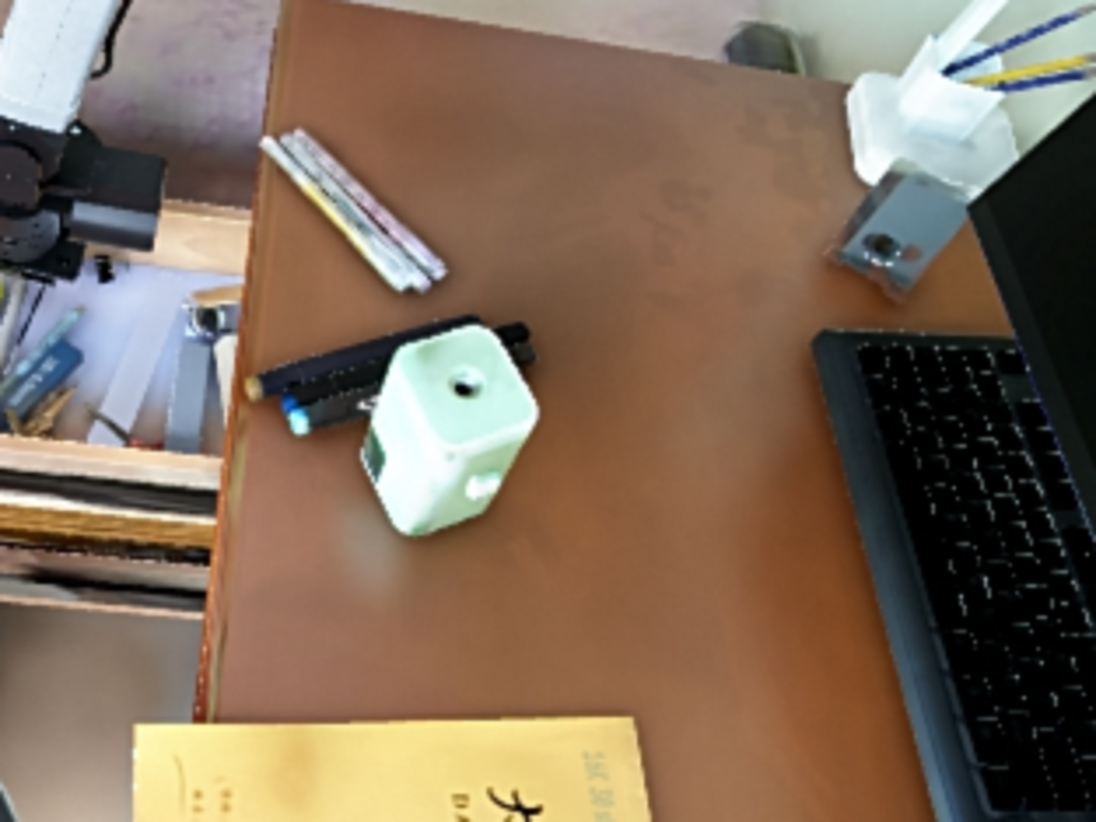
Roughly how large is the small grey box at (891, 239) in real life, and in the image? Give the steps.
Physical size ≈ 8.1 cm
Endpoints: (865, 276), (938, 178)
Apparent size = √((938 − 865)² + (276 − 178)²) = 122 px
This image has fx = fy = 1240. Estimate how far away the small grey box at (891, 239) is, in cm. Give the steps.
Depth = focal length × physical size / apparent size = 1240 × 8.1 / 122 = 82.3 cm
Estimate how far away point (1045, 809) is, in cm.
62.5
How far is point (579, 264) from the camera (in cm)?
82.2
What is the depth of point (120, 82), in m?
1.245
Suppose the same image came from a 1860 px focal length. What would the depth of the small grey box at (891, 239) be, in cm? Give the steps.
Depth = focal length × physical size / apparent size = 1860 × 8.1 / 122 = 123.5 cm
